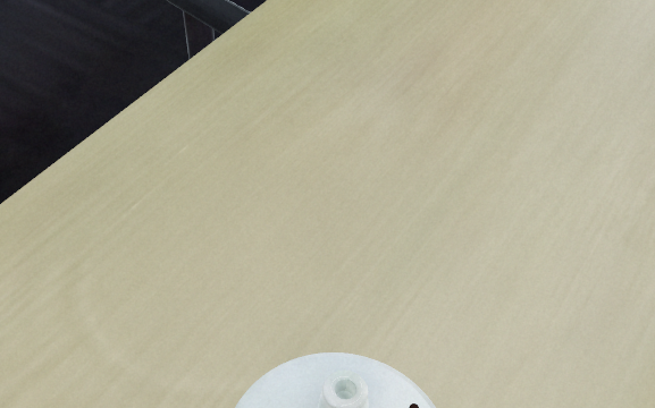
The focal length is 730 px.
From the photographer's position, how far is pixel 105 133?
15.38 inches

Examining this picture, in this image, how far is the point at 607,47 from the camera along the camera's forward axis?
458 millimetres

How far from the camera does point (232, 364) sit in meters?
0.300

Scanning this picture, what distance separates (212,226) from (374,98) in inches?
5.04

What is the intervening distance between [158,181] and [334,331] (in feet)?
0.409

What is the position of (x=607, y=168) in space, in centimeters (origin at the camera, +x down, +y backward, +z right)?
(-1.8, -38.7, 14.5)

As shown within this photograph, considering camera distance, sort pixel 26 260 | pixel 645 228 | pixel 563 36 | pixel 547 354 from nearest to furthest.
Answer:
1. pixel 547 354
2. pixel 26 260
3. pixel 645 228
4. pixel 563 36

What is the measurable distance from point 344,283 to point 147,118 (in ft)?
0.504

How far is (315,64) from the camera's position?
1.434 ft

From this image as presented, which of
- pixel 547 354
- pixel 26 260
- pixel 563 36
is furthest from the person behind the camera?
pixel 563 36

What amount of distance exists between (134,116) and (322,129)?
0.345ft

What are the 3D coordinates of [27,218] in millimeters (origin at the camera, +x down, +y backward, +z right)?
(7, -348, -147)

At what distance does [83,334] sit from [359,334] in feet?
0.391

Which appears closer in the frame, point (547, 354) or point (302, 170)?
point (547, 354)

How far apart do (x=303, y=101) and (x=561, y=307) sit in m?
0.180

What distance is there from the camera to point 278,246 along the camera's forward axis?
1.126 feet

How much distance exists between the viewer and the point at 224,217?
1.161 ft

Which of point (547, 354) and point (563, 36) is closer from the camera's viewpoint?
point (547, 354)

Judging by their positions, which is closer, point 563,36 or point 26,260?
point 26,260

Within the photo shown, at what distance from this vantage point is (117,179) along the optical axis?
0.368 meters

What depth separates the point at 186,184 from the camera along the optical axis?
0.368 meters

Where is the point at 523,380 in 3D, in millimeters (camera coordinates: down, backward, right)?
(73, -301, 81)

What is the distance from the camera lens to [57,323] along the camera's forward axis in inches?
12.18
